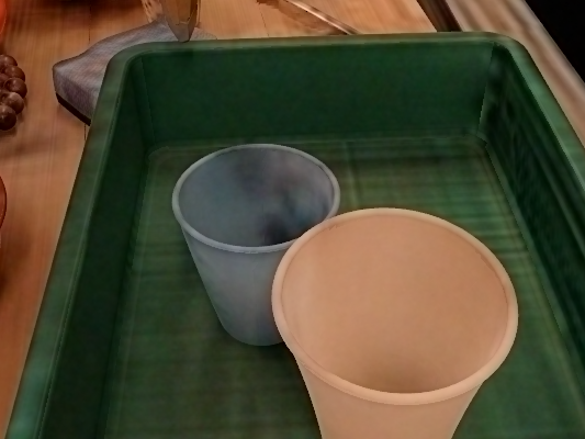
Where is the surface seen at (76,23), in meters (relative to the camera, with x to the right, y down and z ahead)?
(-0.190, -0.172, 0.672)

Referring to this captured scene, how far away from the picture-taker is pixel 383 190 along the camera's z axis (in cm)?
48.9

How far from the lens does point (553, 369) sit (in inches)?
15.04

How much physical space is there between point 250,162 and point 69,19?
37.0 centimetres

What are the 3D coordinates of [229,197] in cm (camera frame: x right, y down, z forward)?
(-3.2, -1.2, 39.5)

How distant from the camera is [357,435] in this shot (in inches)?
10.75

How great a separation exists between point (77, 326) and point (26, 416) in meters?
0.055

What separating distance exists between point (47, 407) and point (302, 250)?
0.363ft

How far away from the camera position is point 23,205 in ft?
1.603

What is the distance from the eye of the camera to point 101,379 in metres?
0.365

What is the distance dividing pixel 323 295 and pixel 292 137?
230 mm

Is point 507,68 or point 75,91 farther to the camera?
point 75,91

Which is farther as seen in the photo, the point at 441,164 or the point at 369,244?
the point at 441,164

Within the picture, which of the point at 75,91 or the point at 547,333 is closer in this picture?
the point at 547,333

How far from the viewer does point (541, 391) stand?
0.372 meters

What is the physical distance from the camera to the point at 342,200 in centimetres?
48.3

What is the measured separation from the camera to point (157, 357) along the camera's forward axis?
1.285 feet
